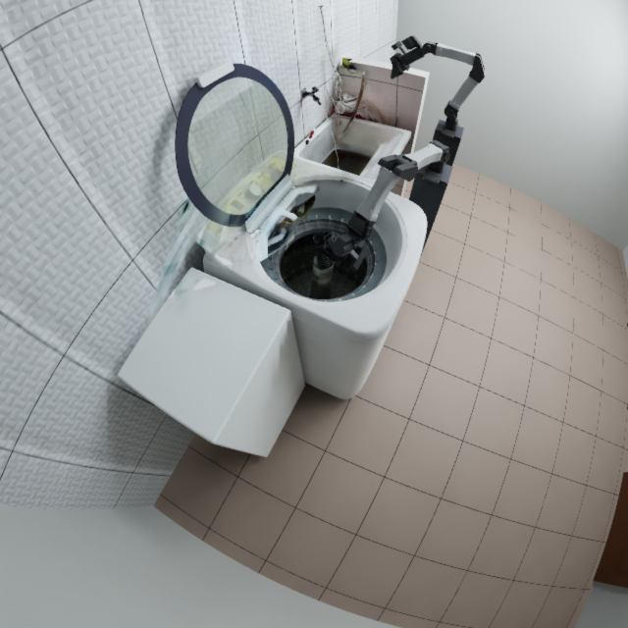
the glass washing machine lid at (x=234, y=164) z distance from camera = 95 centimeters.
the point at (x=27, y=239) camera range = 51 centimeters.
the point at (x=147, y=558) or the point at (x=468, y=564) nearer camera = The point at (x=147, y=558).
